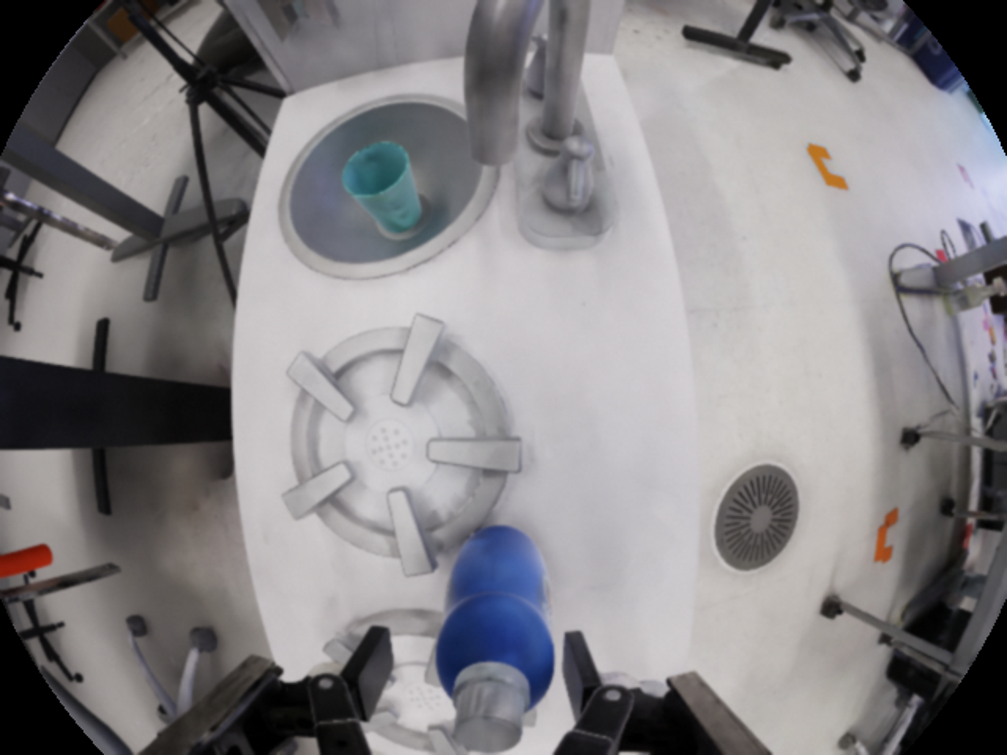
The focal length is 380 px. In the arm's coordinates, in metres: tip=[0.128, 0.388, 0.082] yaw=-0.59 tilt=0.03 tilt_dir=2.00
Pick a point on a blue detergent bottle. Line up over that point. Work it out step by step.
Blue detergent bottle: pixel (493, 573)
Spot straight below the gripper: (487, 575)
Offset right in the picture ≈ 0.007 m
Offset up in the picture ≈ 0.031 m
Picture right, in the arm's axes = (cos(yaw), sin(yaw)) = (cos(-0.59), sin(-0.59)) = (0.831, -0.556)
Picture up, in the arm's axes = (-sin(yaw), cos(yaw)) = (0.556, 0.831)
Move = offset right * picture right + offset up * picture up = 0.007 * (0.831, -0.556) + 0.031 * (0.556, 0.831) = (0.023, 0.022) m
New position = tip + move = (0.128, 0.388) + (0.023, 0.022) = (0.151, 0.410) m
Length of the move = sqrt(0.023^2 + 0.022^2) = 0.032 m
Lined up to begin with (within 0.02 m)? 0.032 >= 0.02, so no
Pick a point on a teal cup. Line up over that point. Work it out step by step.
Teal cup: pixel (364, 175)
Spot straight below the gripper: (487, 575)
Offset right in the picture ≈ -0.097 m
Offset up in the picture ≈ 0.270 m
Picture right, in the arm's axes = (cos(yaw), sin(yaw)) = (cos(-0.59), sin(-0.59)) = (0.831, -0.556)
Picture up, in the arm's axes = (-sin(yaw), cos(yaw)) = (0.556, 0.831)
Move = offset right * picture right + offset up * picture up = -0.097 * (0.831, -0.556) + 0.270 * (0.556, 0.831) = (0.070, 0.278) m
New position = tip + move = (0.128, 0.388) + (0.070, 0.278) = (0.198, 0.666) m
Length of the move = sqrt(0.070^2 + 0.278^2) = 0.287 m
Lined up to begin with (within 0.02 m)? 0.287 >= 0.02, so no
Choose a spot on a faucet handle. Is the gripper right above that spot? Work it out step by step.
Faucet handle: pixel (573, 194)
Spot straight below the gripper: (487, 575)
Offset right in the picture ≈ 0.042 m
Offset up in the picture ≈ 0.192 m
Picture right, in the arm's axes = (cos(yaw), sin(yaw)) = (cos(-0.59), sin(-0.59)) = (0.831, -0.556)
Picture up, in the arm's axes = (-sin(yaw), cos(yaw)) = (0.556, 0.831)
Move = offset right * picture right + offset up * picture up = 0.042 * (0.831, -0.556) + 0.192 * (0.556, 0.831) = (0.142, 0.136) m
New position = tip + move = (0.128, 0.388) + (0.142, 0.136) = (0.270, 0.524) m
Length of the move = sqrt(0.142^2 + 0.136^2) = 0.197 m
Lined up (within 0.02 m)? 0.197 >= 0.02, so no
